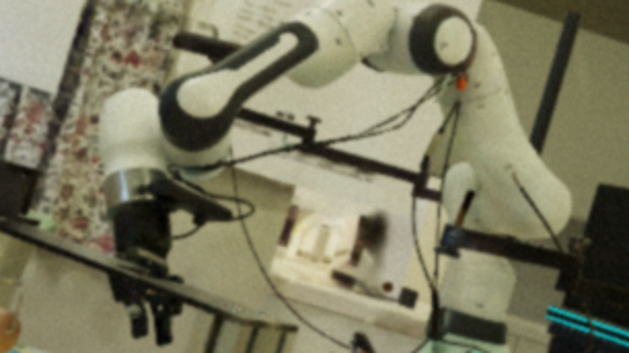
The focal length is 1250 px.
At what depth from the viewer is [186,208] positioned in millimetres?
1624

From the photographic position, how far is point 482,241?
1450 millimetres

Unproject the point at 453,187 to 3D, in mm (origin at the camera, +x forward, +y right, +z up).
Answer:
(2073, 228, -19)

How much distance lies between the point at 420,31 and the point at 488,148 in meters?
0.250

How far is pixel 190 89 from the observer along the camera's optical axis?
1.609 metres

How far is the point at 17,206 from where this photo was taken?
102.3 cm

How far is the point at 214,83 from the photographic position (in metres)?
1.624

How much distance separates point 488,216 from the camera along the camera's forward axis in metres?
2.003

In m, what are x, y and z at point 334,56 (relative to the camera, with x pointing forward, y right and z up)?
(1.760, 0.027, 0.168)

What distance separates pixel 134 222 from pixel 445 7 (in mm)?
558

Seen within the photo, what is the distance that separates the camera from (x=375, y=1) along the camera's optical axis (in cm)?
180.4

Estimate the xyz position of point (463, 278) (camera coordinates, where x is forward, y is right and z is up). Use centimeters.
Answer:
(199.8, 23.7, -16.2)

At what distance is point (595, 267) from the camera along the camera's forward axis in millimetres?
2274

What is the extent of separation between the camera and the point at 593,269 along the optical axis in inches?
89.65

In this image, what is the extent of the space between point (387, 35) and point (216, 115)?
0.367m
